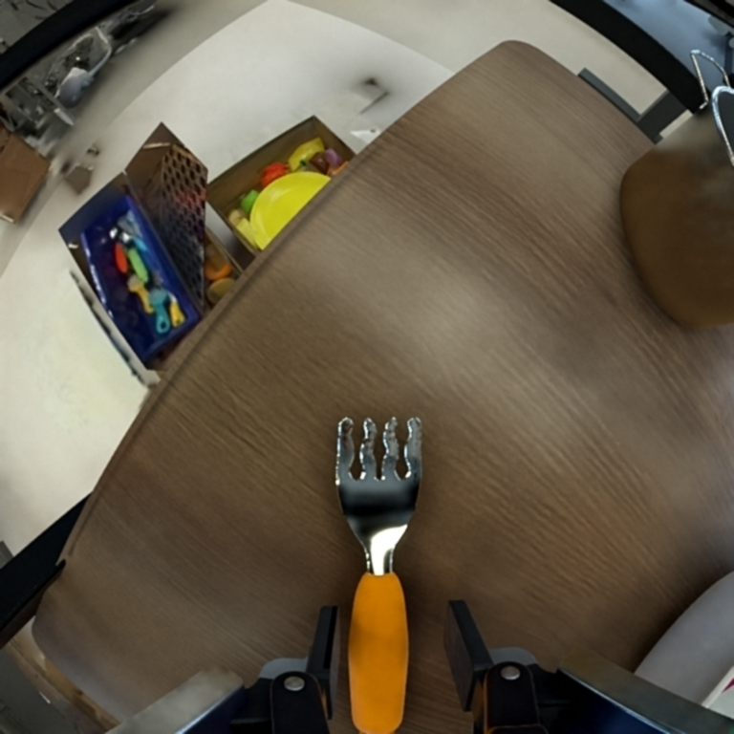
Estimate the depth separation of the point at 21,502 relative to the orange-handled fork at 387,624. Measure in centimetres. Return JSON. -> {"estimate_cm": 66.6}
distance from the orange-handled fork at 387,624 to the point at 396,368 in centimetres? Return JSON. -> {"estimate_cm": 8.5}
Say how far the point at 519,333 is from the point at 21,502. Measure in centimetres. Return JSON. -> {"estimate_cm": 143.7}
